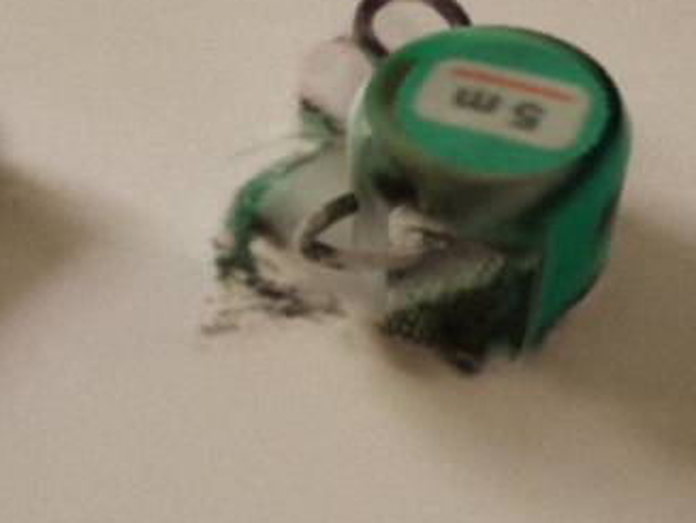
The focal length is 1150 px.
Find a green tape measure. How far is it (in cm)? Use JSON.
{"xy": [475, 131], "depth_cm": 23.3}
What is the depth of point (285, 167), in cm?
29.0
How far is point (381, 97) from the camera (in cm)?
24.3
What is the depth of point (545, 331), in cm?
24.8
